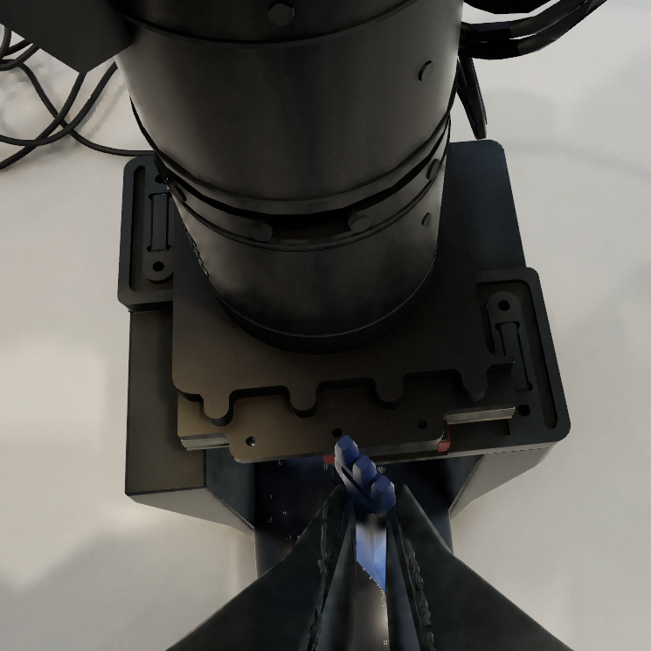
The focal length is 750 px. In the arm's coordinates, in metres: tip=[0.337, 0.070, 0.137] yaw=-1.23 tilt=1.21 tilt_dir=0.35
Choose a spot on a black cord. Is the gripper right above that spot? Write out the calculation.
Black cord: pixel (11, 63)
Spot straight below the gripper: (381, 564)
Gap right in the picture ≈ -0.165 m
Gap up in the picture ≈ 0.218 m
Picture right, in the arm's axes = (cos(yaw), sin(yaw)) = (cos(-1.23), sin(-1.23)) = (0.334, -0.942)
Picture up, in the arm's axes = (-sin(yaw), cos(yaw)) = (0.942, 0.334)
Move = gap right × picture right + gap up × picture up = -0.165 × (0.334, -0.942) + 0.218 × (0.942, 0.334) = (0.150, 0.228) m
Goal = tip + move = (0.337, 0.070) + (0.150, 0.228) = (0.487, 0.298) m
Length of the move = √(0.150² + 0.228²) = 0.273 m
Lined up (within 0.02 m)? 0.273 ≥ 0.02, so no
